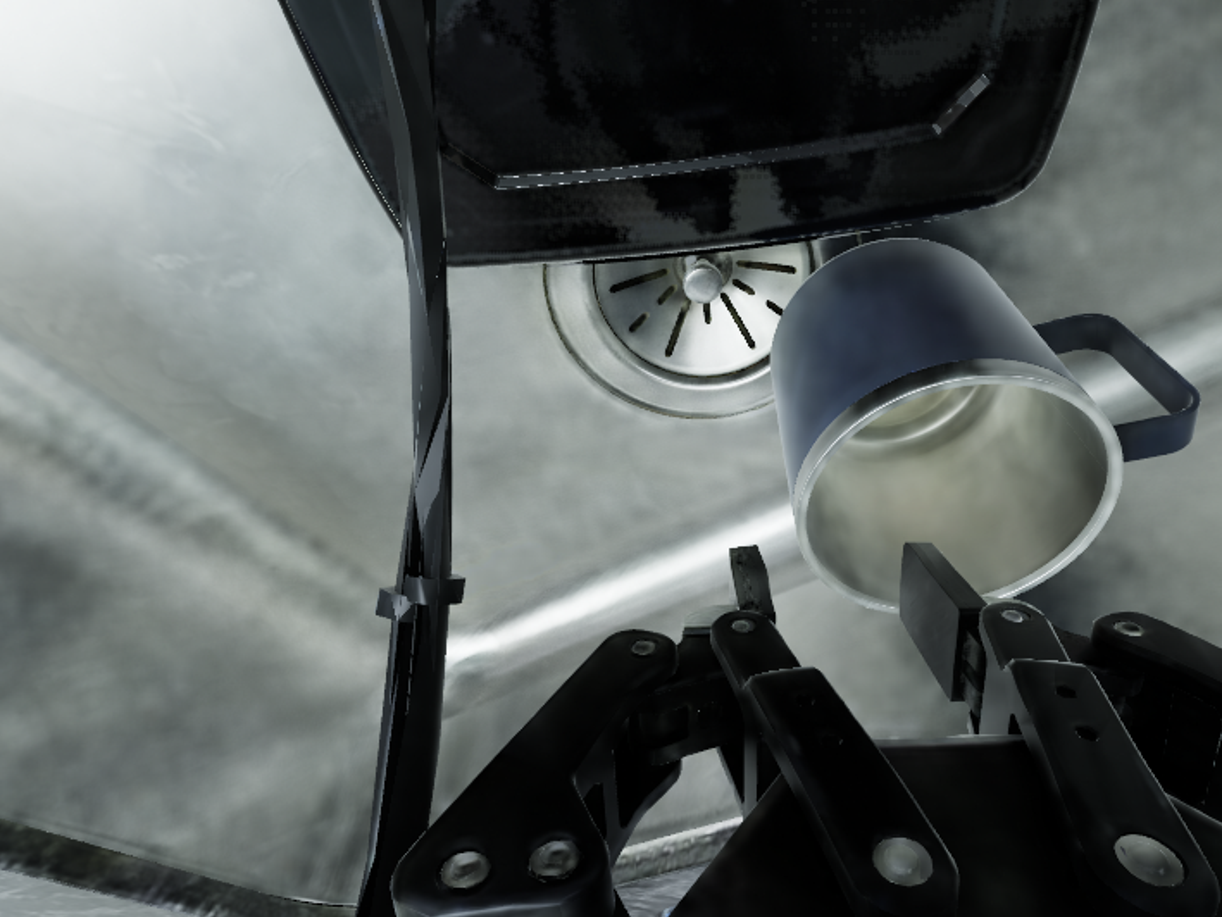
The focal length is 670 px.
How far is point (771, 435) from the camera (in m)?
0.296
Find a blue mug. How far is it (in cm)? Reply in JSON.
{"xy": [931, 426], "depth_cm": 27.0}
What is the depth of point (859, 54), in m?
0.159
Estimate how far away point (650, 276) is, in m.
0.267
